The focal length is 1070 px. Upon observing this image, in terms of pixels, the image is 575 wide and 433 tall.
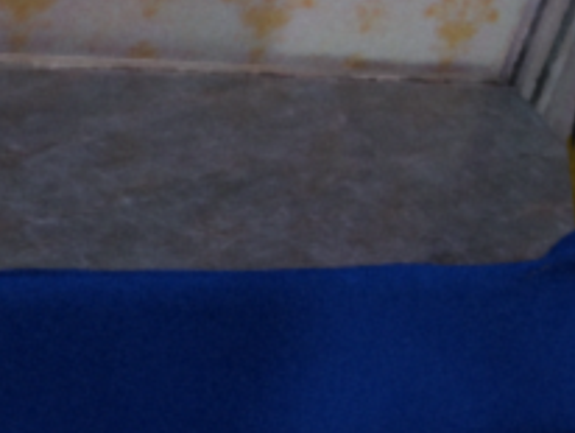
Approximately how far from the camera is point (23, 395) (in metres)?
0.327

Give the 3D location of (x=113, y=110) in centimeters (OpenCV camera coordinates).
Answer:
(-9.0, -5.6, 58.7)

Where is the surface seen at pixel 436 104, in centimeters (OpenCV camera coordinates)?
(9.6, -7.2, 68.6)

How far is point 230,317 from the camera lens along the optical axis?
1.110 feet

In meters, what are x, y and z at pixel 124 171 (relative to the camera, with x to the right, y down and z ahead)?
(-0.078, -0.022, 0.544)

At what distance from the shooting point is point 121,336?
32.8 cm

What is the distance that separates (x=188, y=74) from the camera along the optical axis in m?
0.638

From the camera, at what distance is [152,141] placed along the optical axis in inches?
22.53

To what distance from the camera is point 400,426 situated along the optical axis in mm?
390

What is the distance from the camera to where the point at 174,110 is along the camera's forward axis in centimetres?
60.2

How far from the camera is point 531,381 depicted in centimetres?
40.3

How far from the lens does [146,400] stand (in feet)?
1.128
